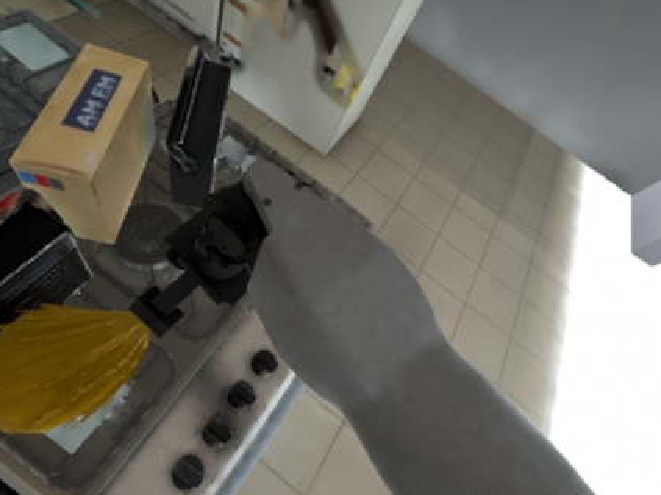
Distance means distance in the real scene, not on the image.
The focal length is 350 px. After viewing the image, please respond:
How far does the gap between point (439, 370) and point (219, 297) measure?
253mm

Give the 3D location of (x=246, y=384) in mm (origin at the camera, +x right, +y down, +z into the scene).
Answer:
(-136, 218, 542)

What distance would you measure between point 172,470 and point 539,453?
0.455 meters

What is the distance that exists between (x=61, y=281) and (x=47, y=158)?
0.157 m

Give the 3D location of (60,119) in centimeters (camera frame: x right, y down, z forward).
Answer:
(-34.7, -16.3, 42.5)

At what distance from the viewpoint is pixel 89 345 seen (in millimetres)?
361

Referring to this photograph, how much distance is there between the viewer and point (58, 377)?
31.9 centimetres

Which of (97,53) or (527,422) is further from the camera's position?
(97,53)

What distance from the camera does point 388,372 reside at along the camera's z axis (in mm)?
216

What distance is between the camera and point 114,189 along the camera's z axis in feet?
1.593

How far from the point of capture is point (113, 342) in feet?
1.251

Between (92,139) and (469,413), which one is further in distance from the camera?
(92,139)

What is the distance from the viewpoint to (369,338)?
0.219 m

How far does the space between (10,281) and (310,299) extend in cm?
35.6

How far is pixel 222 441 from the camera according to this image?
1.571 ft

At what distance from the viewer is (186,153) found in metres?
0.499

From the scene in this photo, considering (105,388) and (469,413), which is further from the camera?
(105,388)
